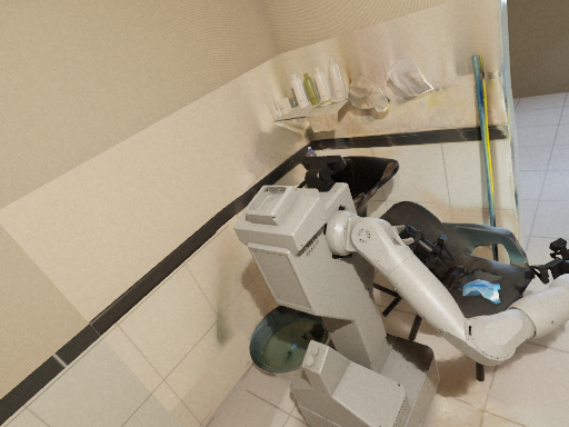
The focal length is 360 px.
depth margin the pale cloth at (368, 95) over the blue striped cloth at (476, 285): 1.0 ft.
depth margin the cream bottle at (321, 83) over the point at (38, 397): 2.2 ft.
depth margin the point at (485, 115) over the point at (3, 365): 1.3 ft.
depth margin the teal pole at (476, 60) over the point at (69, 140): 0.8 ft.
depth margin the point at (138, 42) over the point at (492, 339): 2.2 ft.
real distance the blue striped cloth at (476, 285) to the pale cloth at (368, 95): 3.6 ft.
